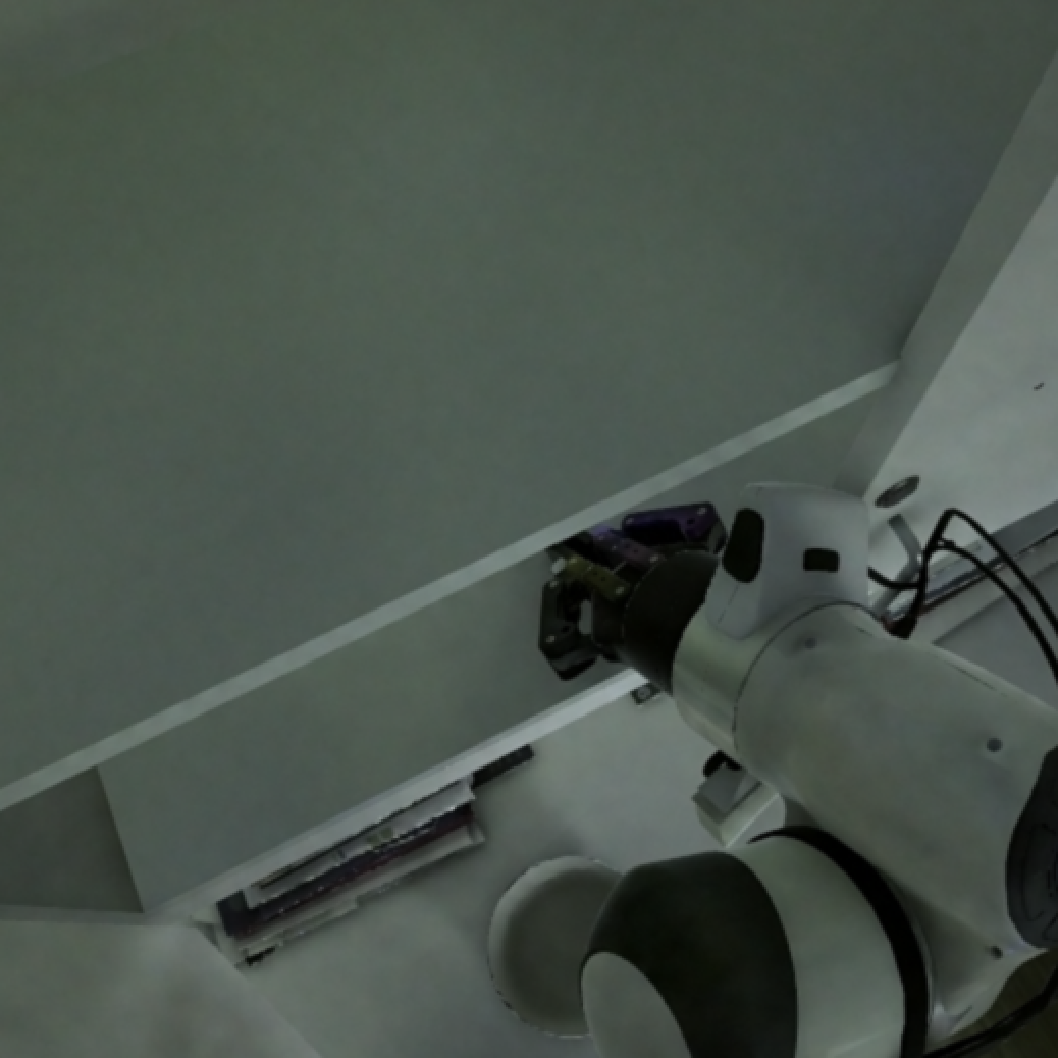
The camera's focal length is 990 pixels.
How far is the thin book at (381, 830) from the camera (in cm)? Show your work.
Real span ~ 26.3 cm
Endpoints: (246, 898), (470, 787)
Apparent span = sqrt((470 - 246)**2 + (898 - 787)**2) = 250 px
Depth = focal length * real span / apparent span = 990 * 26.3 / 250 = 104.1 cm
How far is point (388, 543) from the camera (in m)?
0.364
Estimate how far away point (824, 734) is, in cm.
37.5
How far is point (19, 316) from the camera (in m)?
0.407
